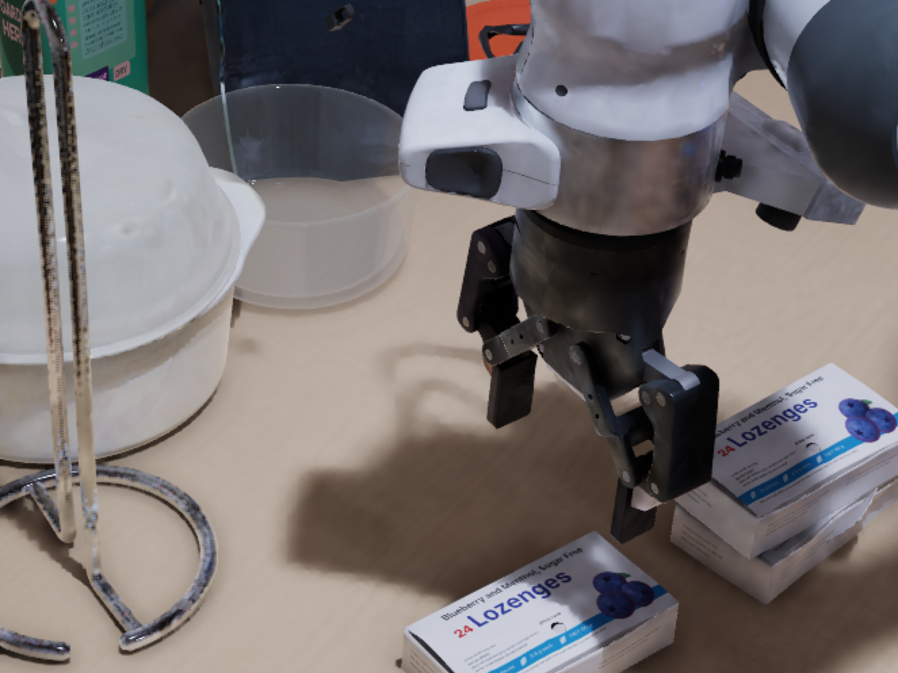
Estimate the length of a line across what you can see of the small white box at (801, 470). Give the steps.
Physical size ≈ 7.1 cm
Edge pixels: (760, 400), (828, 515)
Size in the image = sqrt((828 - 760)^2 + (515 - 400)^2) = 134 px
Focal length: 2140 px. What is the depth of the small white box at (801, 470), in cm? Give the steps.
Depth = focal length * physical size / size in the image = 2140 * 7.1 / 134 = 113.4 cm
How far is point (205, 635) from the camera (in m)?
1.046
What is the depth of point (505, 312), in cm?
100.2
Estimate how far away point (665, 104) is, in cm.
82.1
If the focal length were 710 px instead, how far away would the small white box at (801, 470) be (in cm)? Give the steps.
Depth = focal length * physical size / size in the image = 710 * 7.1 / 134 = 37.6 cm
